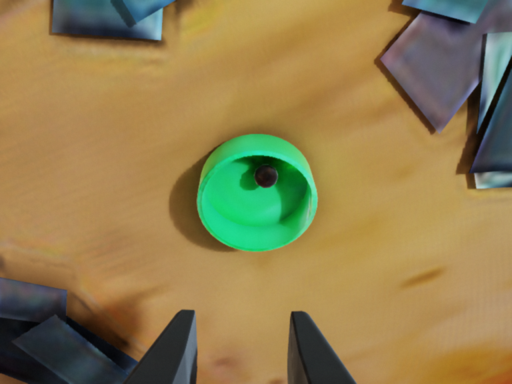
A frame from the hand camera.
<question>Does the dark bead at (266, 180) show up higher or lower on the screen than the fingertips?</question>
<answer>Higher.</answer>
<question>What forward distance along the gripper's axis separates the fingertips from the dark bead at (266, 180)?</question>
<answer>4.2 centimetres forward.</answer>
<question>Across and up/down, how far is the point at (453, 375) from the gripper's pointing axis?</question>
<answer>7.0 centimetres right; 7.3 centimetres down.</answer>
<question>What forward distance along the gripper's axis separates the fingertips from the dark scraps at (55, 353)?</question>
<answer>4.3 centimetres forward.</answer>
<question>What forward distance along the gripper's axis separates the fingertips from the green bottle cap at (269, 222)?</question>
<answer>4.9 centimetres forward.</answer>
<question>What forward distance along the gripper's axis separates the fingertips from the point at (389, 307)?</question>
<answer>5.2 centimetres forward.</answer>
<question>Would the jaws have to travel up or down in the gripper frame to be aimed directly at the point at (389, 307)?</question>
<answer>Down.</answer>
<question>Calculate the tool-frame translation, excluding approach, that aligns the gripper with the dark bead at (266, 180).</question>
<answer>0.5 centimetres right; 1.0 centimetres up.</answer>
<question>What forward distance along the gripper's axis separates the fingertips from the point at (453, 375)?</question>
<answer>5.3 centimetres forward.</answer>
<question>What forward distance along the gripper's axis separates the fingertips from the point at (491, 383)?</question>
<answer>5.4 centimetres forward.</answer>
